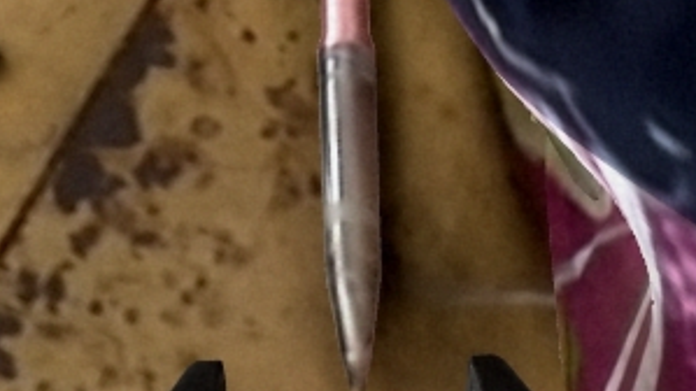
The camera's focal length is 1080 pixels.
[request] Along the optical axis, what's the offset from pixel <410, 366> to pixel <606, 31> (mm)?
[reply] -46
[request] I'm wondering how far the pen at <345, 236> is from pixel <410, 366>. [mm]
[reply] 20
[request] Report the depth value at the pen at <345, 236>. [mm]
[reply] 140
